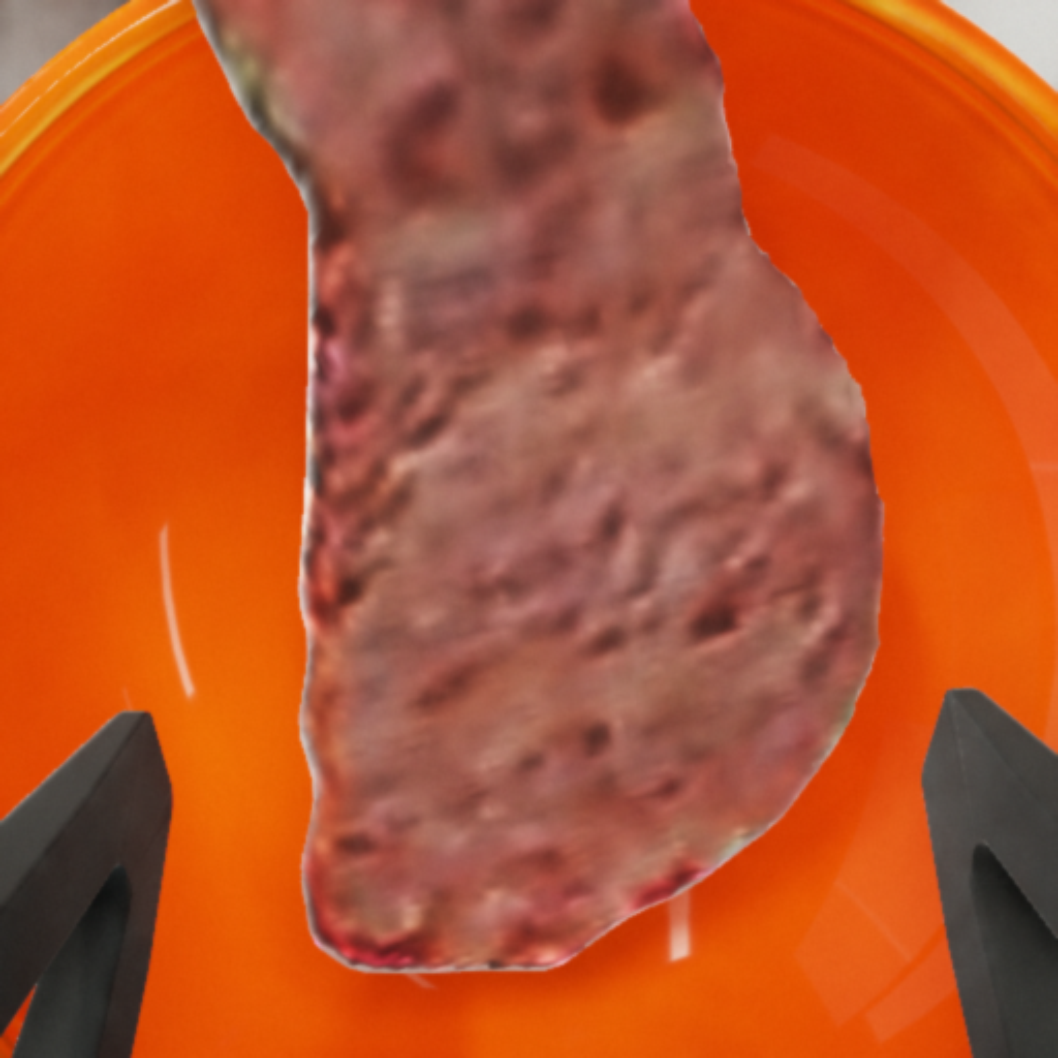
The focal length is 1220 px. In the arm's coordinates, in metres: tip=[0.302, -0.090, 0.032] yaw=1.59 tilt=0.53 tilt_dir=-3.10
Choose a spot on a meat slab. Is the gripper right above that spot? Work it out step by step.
Meat slab: at (536, 337)
Where the gripper would land: (545, 702)
Gap right in the image ≈ -0.001 m
Gap up in the image ≈ 0.041 m
Image right, in the arm's axes = (cos(yaw), sin(yaw)) = (cos(1.59), sin(1.59)) = (-0.019, 1.000)
Image up, in the arm's axes = (-sin(yaw), cos(yaw)) = (-1.000, -0.019)
Move = gap right × image right + gap up × image up = -0.001 × (-0.019, 1.000) + 0.041 × (-1.000, -0.019) = (-0.041, -0.002) m
Target = tip + move = (0.302, -0.090) + (-0.041, -0.002) = (0.261, -0.092) m
Length of the move = √((-0.041)² + (-0.002)²) = 0.041 m
Lined up (within 0.02 m)? 0.041 ≥ 0.02, so no
